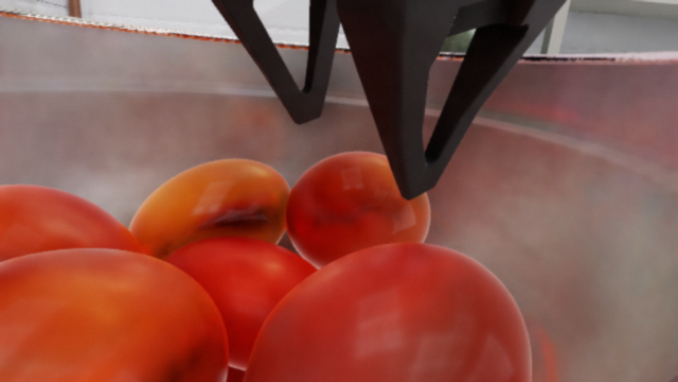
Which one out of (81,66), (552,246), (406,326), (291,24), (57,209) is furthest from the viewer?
(291,24)

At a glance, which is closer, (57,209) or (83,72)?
(57,209)

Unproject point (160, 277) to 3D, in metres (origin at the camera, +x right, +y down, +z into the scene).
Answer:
(-0.036, 0.017, 0.077)

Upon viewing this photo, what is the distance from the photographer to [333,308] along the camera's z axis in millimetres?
71

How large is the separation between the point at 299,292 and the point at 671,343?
66 millimetres

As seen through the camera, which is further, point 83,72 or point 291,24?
point 291,24

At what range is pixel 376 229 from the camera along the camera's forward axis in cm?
14.9

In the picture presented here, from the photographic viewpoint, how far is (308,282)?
0.083 meters

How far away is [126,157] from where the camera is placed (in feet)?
0.633

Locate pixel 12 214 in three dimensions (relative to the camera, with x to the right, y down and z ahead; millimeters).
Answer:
(-87, 6, 101)

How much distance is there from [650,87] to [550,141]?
0.036 m

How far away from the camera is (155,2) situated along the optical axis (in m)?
0.949

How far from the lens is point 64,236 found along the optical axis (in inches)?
4.05

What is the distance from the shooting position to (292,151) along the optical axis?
0.226 m

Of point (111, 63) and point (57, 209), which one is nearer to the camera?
point (57, 209)

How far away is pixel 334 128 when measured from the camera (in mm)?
220

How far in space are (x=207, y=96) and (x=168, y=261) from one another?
0.110 m

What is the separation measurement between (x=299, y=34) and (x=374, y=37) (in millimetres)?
1002

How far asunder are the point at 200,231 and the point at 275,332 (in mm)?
82

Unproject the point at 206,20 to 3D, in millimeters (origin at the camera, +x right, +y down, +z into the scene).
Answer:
(-339, -434, 973)

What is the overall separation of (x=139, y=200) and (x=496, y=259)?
0.565 ft

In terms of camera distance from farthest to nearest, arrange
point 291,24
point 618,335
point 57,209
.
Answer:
point 291,24 → point 57,209 → point 618,335

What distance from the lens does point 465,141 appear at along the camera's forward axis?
0.583 ft
